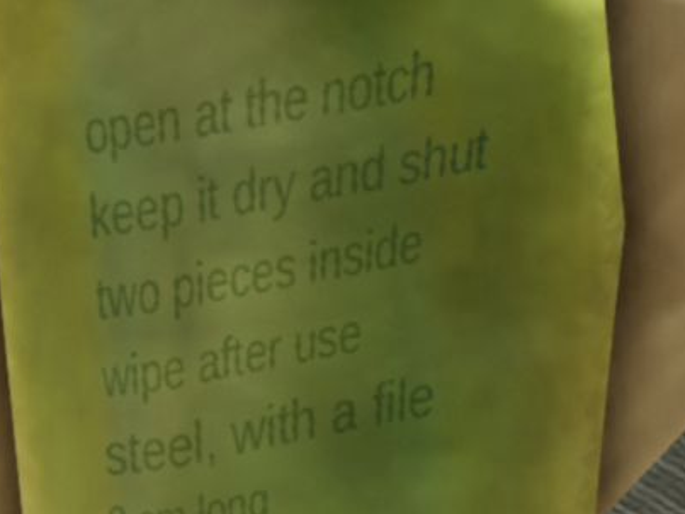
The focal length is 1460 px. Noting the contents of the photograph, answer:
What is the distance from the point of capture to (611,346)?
0.476ft

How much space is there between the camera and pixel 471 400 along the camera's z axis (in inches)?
5.60

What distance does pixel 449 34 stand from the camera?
12.3cm

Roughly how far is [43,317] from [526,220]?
47mm

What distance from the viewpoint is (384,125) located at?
0.128 meters

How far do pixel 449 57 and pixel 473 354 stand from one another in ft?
0.101

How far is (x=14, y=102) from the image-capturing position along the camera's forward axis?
5.19 inches

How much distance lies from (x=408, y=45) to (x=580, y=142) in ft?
0.062

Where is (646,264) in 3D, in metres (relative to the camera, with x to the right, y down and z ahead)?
(0.031, 0.001, 0.147)

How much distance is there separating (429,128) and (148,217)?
2.7 centimetres

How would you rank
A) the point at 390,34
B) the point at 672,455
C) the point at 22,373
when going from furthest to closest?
the point at 672,455
the point at 22,373
the point at 390,34

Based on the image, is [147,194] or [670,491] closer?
[147,194]

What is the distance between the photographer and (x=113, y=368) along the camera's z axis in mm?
141

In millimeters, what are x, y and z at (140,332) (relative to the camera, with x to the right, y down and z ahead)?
(-19, 7, 139)

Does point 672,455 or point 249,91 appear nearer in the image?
point 249,91

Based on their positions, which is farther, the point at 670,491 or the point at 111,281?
the point at 670,491

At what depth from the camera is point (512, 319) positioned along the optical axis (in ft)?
0.457

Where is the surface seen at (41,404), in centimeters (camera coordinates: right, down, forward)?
(-3.0, 1.5, 14.5)

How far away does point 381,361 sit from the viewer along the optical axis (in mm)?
140

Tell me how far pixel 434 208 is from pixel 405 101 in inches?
0.44

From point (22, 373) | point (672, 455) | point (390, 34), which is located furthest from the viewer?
point (672, 455)

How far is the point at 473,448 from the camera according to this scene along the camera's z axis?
144mm

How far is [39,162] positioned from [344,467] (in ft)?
0.138
